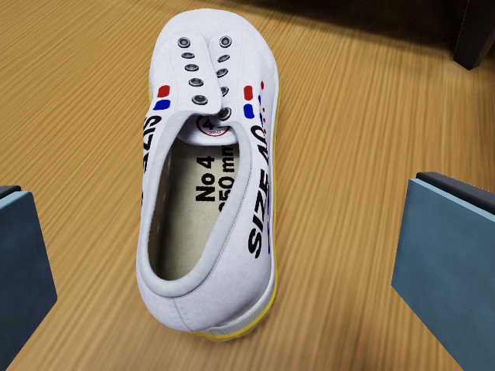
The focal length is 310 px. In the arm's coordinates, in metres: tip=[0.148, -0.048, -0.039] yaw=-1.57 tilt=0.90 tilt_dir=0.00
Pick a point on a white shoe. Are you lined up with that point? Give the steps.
White shoe: pixel (199, 138)
Where the gripper would land, going straight down: (224, 279)
Gap right in the picture ≈ -0.012 m
Gap up in the picture ≈ 0.086 m
Picture right, in the arm's axes = (cos(yaw), sin(yaw)) = (cos(-1.57), sin(-1.57)) = (0.001, -1.000)
Picture up, in the arm's axes = (-sin(yaw), cos(yaw)) = (1.000, 0.001)
Move = gap right × picture right + gap up × picture up = -0.012 × (0.001, -1.000) + 0.086 × (1.000, 0.001) = (0.086, 0.012) m
Target = tip + move = (0.148, -0.048) + (0.086, 0.012) = (0.234, -0.036) m
Distance to move = √(0.086² + 0.012²) = 0.087 m
Lined up (within 0.02 m)? 0.087 ≥ 0.02, so no
